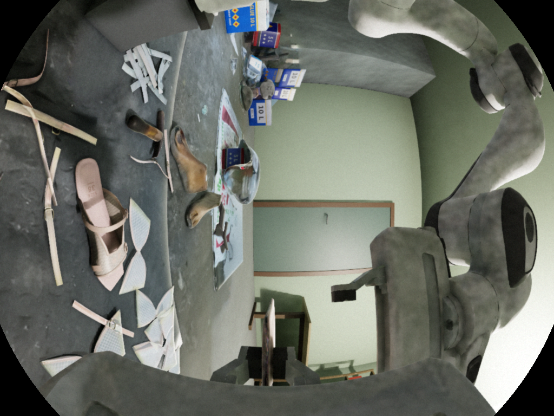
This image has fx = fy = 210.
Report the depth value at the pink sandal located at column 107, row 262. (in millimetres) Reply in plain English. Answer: The camera's distance to the pink sandal located at column 107, row 262 comes out to 271 millimetres.
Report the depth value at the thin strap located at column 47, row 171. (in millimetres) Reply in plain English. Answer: The camera's distance to the thin strap located at column 47, row 171 comes out to 158 millimetres.
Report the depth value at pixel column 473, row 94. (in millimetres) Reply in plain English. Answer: The camera's distance to pixel column 473, row 94 comes out to 273 millimetres.
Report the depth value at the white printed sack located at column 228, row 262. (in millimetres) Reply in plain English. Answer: The camera's distance to the white printed sack located at column 228, row 262 comes out to 1284 millimetres.
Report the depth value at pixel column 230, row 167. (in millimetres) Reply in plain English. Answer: The camera's distance to pixel column 230, row 167 comes out to 1097 millimetres.
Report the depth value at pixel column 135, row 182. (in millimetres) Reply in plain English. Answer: The camera's distance to pixel column 135, row 182 comes out to 408 millimetres.
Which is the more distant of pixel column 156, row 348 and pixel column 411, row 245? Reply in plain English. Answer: Seen from the camera, of pixel column 156, row 348 and pixel column 411, row 245 the further one is pixel column 156, row 348.
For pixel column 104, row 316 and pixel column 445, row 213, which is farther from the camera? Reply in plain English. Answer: Comparing pixel column 104, row 316 with pixel column 445, row 213, the object at greater depth is pixel column 104, row 316.
